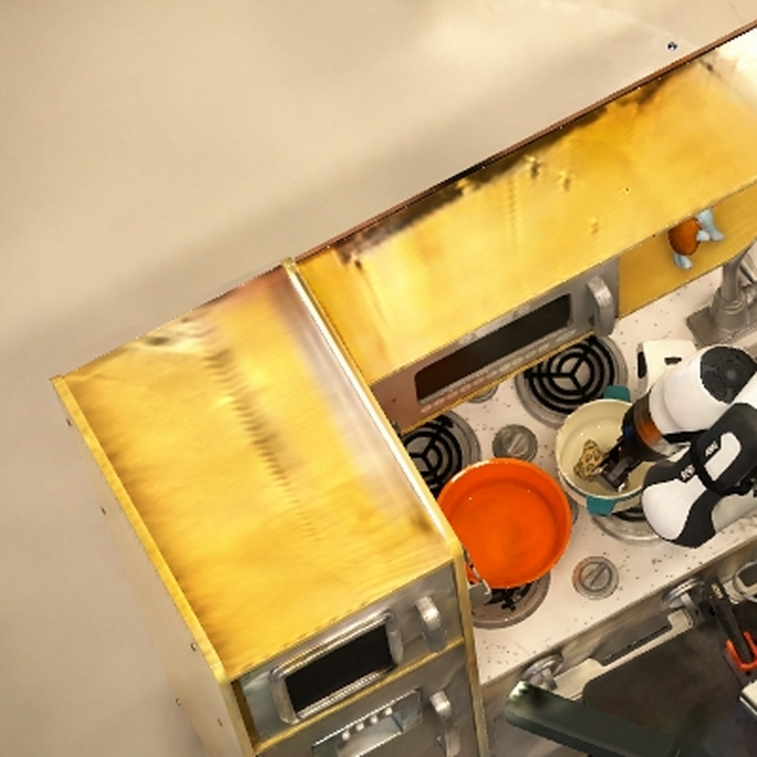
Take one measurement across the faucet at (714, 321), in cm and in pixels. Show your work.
True size ≈ 8.5 cm
Opposite edges: (692, 334), (753, 300)
Size in the image = sqrt((753 - 692)^2 + (334 - 300)^2) = 70 px
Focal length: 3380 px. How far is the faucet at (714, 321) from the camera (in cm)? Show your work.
Depth = focal length * true size / size in the image = 3380 * 8.5 / 70 = 410.4 cm
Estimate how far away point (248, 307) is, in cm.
357.9
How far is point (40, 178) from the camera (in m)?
4.773
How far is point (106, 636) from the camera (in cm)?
450.2
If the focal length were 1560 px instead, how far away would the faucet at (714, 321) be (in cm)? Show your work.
Depth = focal length * true size / size in the image = 1560 * 8.5 / 70 = 189.4 cm
